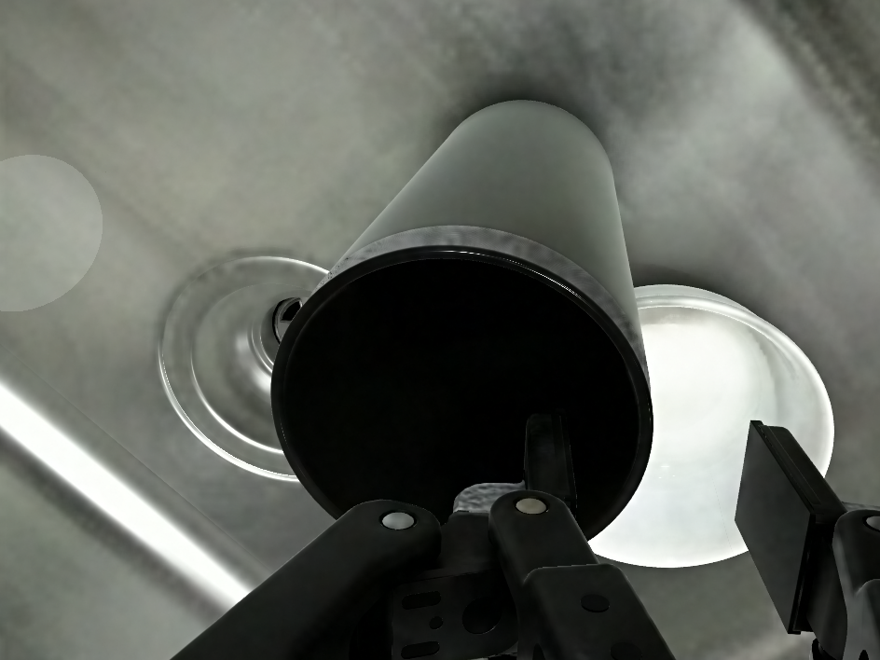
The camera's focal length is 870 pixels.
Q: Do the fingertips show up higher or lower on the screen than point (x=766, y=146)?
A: lower
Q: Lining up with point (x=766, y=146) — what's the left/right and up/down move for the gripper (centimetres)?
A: right 6.2cm / up 4.6cm
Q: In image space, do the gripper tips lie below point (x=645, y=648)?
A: no
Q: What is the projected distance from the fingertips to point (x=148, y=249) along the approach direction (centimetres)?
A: about 19.8cm
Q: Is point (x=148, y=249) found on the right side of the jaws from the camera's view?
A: no
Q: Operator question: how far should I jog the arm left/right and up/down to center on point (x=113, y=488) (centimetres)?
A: left 21.8cm / down 11.8cm
